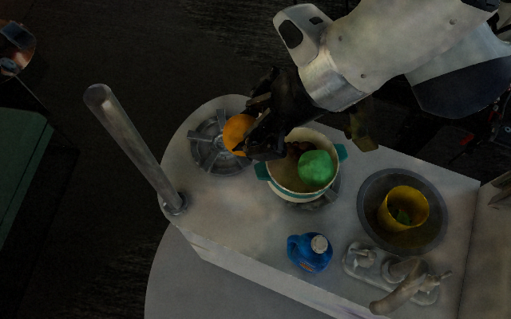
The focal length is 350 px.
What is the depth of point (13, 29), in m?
1.868
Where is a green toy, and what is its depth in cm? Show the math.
Pixel: (319, 166)
Endpoints: (315, 149), (315, 186)
Span in pixels = 186 − 149 = 37 px
Actual span ≈ 6.2 cm
Distance from the camera = focal length × actual span / span in pixels = 350 × 6.2 / 37 = 58.6 cm
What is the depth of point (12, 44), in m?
1.864
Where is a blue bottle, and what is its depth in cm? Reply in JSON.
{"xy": [306, 262], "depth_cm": 54.1}
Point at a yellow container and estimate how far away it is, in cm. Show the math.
Pixel: (409, 203)
Endpoints: (376, 214), (426, 200)
Span in pixels = √((426 − 376)² + (214 − 200)²) = 52 px
Actual span ≈ 9.3 cm
Distance from the camera = focal length × actual span / span in pixels = 350 × 9.3 / 52 = 62.6 cm
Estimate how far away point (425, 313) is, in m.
0.575
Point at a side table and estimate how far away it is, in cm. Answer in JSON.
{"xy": [26, 61], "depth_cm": 181.9}
